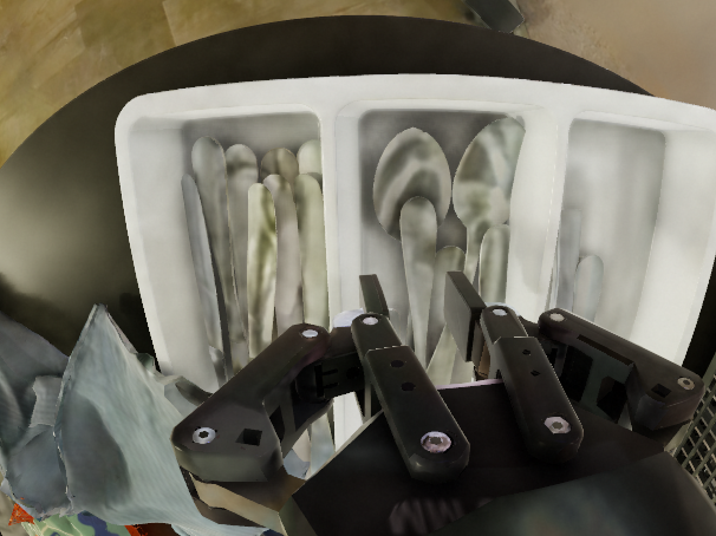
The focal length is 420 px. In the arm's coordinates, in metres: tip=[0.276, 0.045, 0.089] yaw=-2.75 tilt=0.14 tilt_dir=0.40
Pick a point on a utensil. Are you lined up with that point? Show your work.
Utensil: pixel (220, 233)
Spot straight below the gripper: (409, 265)
Offset right in the picture ~ -0.097 m
Offset up in the picture ~ 0.015 m
Picture right, in the arm's axes = (cos(yaw), sin(yaw)) = (cos(-2.75), sin(-2.75)) = (-0.924, -0.382)
Picture up, in the arm's axes = (-sin(yaw), cos(yaw)) = (0.382, -0.924)
Move = offset right * picture right + offset up * picture up = -0.097 * (-0.924, -0.382) + 0.015 * (0.382, -0.924) = (0.095, 0.023) m
New position = tip + move = (0.276, 0.045) + (0.095, 0.023) = (0.371, 0.068) m
Length of the move = sqrt(0.095**2 + 0.023**2) = 0.098 m
Lined up (within 0.02 m)? 0.098 >= 0.02, so no
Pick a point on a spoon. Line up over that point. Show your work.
Spoon: pixel (418, 233)
Spot straight below the gripper: (409, 265)
Offset right in the picture ~ 0.004 m
Offset up in the picture ~ 0.016 m
Picture right, in the arm's axes = (cos(yaw), sin(yaw)) = (cos(-2.75), sin(-2.75)) = (-0.924, -0.382)
Picture up, in the arm's axes = (-sin(yaw), cos(yaw)) = (0.382, -0.924)
Move = offset right * picture right + offset up * picture up = 0.004 * (-0.924, -0.382) + 0.016 * (0.382, -0.924) = (0.002, -0.016) m
New position = tip + move = (0.276, 0.045) + (0.002, -0.016) = (0.278, 0.029) m
Length of the move = sqrt(0.002**2 + (-0.016)**2) = 0.016 m
Lined up before moving (within 0.02 m)? 0.016 < 0.02, so yes
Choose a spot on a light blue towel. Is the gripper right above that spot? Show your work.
Light blue towel: pixel (108, 449)
Spot straight below the gripper: (409, 265)
Offset right in the picture ~ -0.196 m
Offset up in the picture ~ -0.128 m
Picture right, in the arm's axes = (cos(yaw), sin(yaw)) = (cos(-2.75), sin(-2.75)) = (-0.924, -0.382)
Picture up, in the arm's axes = (-sin(yaw), cos(yaw)) = (0.382, -0.924)
Move = offset right * picture right + offset up * picture up = -0.196 * (-0.924, -0.382) + (-0.128) * (0.382, -0.924) = (0.132, 0.193) m
New position = tip + move = (0.276, 0.045) + (0.132, 0.193) = (0.408, 0.238) m
Length of the move = sqrt(0.132**2 + 0.193**2) = 0.234 m
Lined up (within 0.02 m)? 0.234 >= 0.02, so no
